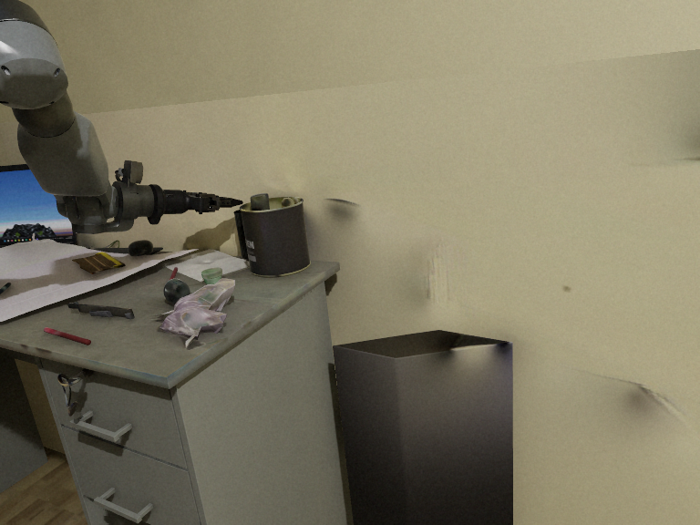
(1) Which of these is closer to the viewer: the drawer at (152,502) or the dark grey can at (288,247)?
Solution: The drawer.
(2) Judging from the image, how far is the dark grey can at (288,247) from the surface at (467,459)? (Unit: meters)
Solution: 0.543 metres.
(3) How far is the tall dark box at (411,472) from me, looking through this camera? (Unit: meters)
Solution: 1.022 metres.
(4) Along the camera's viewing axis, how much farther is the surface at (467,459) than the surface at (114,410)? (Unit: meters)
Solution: 0.183 metres.
